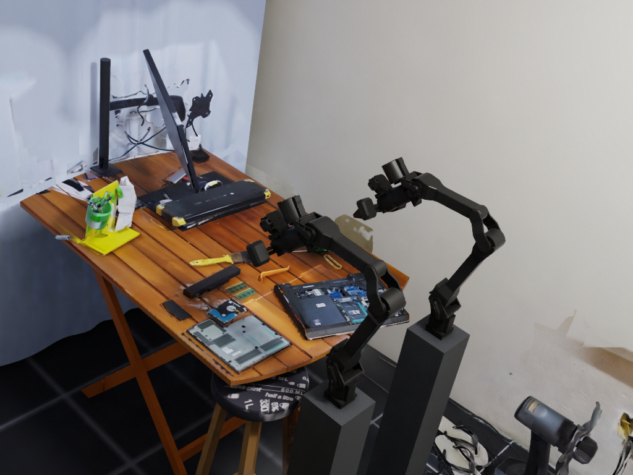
The white paper at [130, 196] is at a depth of 2.58 m.
Straight-line distance, the flip flop at [466, 464] to pixel [201, 202]: 1.42 m.
A straight line from the open black laptop at [301, 302] to the black box at [208, 202] would be 0.58 m long.
